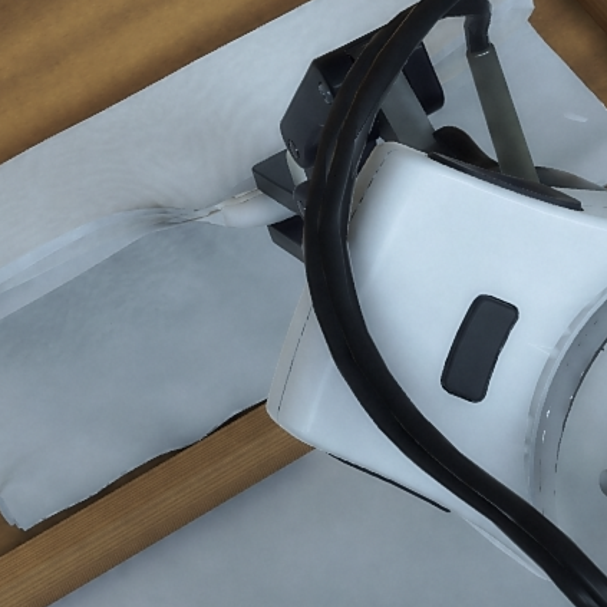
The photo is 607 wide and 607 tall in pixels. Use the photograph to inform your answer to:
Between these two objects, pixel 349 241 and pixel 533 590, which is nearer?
pixel 349 241

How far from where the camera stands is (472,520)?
0.603 m

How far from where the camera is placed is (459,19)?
2.727 ft

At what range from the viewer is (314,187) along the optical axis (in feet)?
1.920

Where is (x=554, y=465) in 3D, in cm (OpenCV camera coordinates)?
(5.0, 3.2, 59.1)

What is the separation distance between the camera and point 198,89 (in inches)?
32.60

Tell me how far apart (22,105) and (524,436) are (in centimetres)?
33.2

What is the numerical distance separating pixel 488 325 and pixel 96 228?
0.224 meters

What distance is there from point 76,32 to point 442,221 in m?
0.338

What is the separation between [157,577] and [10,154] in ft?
0.472

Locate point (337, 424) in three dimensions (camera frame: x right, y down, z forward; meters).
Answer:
(0.007, 0.024, 0.595)

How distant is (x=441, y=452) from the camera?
564mm

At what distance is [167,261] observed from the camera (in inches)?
33.64

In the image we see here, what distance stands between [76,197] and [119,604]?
11.2cm

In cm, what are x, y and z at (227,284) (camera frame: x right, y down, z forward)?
(-2.2, -0.5, 84.9)

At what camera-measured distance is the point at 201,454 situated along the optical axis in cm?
81.1

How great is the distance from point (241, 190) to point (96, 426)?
0.256 feet

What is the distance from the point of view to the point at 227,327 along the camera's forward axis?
2.758ft

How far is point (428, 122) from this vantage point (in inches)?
27.64
